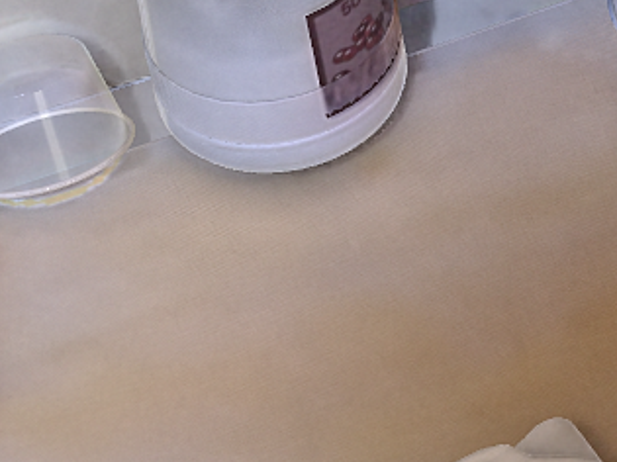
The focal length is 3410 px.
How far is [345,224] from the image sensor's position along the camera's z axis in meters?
1.862

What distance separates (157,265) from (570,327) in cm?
23.2

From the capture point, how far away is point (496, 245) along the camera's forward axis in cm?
183.8

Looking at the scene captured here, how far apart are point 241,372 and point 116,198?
15.0cm

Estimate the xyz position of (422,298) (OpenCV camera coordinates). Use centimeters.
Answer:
(6.1, 3.6, 182.0)

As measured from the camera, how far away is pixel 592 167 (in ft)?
6.124

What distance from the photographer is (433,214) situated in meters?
1.858

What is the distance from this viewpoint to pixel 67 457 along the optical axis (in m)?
1.779

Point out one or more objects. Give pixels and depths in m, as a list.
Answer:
- clear plastic cup (8, 94): 1.879 m
- plastic jar (328, 40): 1.823 m

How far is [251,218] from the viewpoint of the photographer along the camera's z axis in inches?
73.75

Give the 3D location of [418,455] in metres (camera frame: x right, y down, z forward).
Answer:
(0.056, 0.115, 1.752)

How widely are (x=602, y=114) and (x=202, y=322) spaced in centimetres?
25.5

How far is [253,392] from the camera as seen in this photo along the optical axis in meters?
1.792

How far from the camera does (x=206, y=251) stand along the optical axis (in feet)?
6.106

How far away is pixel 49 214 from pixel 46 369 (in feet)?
0.363
